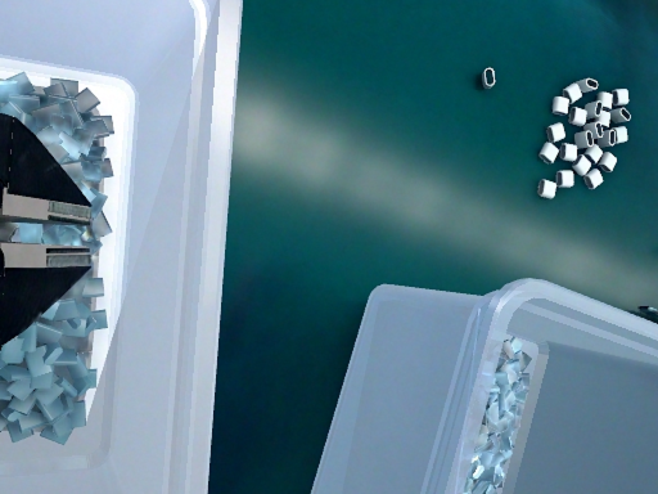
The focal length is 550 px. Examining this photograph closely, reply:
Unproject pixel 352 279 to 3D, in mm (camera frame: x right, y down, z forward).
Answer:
(13, 18, 306)

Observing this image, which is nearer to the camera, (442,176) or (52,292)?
(52,292)

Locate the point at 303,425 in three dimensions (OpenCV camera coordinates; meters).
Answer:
(-0.013, 0.096, 0.297)

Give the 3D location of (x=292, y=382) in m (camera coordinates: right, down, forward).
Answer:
(-0.020, 0.072, 0.294)

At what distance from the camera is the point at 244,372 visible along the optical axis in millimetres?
284

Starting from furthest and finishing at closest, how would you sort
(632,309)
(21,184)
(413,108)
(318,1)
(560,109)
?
1. (632,309)
2. (560,109)
3. (413,108)
4. (318,1)
5. (21,184)

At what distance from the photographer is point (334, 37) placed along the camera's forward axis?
0.978ft

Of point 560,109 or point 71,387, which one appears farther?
point 560,109

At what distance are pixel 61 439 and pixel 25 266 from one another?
0.147 m

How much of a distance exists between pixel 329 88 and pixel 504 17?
0.129 meters

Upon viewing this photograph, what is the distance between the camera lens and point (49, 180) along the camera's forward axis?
5.42 inches

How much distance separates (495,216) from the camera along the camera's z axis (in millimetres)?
342

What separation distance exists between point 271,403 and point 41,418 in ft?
0.353

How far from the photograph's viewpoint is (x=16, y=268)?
0.413 feet

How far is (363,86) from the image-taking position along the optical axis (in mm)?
305

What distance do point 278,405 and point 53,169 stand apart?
7.43 inches

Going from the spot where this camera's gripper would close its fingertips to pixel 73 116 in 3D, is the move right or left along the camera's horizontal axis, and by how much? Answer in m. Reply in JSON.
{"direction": "left", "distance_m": 0.026}

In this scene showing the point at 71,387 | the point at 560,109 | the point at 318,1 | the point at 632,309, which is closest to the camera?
the point at 71,387

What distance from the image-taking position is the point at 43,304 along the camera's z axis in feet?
0.449

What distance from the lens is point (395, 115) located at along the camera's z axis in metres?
0.313

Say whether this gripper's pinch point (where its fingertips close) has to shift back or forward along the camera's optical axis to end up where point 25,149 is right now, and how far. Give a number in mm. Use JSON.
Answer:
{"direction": "back", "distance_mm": 29}

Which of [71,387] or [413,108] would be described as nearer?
[71,387]

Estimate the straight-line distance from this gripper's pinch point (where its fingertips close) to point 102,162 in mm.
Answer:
96

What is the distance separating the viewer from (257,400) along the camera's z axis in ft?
0.940

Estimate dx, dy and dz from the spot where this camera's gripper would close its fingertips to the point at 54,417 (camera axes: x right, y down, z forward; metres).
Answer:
(-0.033, 0.075, 0.074)

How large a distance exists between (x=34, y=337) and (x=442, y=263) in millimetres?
216

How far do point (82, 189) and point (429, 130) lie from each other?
19.1cm
